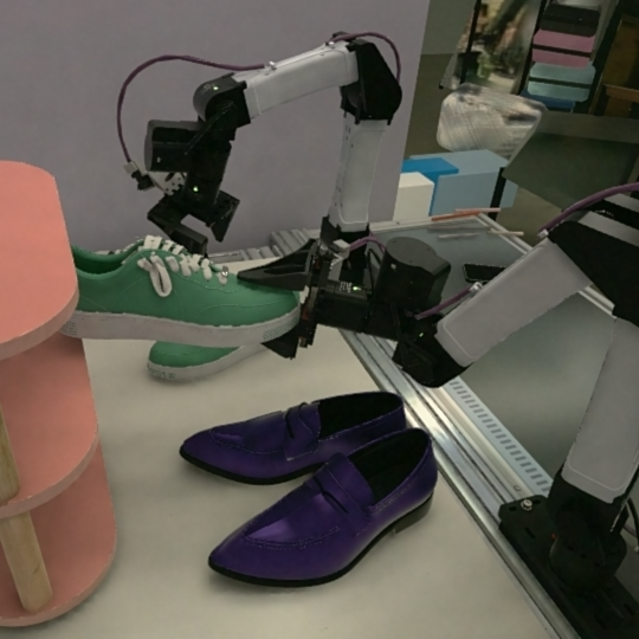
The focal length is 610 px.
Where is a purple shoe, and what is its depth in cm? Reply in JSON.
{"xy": [368, 477], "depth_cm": 77.5}
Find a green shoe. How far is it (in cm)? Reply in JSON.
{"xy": [96, 318], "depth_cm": 67.7}
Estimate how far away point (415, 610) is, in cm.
66.2
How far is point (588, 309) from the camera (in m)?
1.182
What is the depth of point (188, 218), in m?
1.340
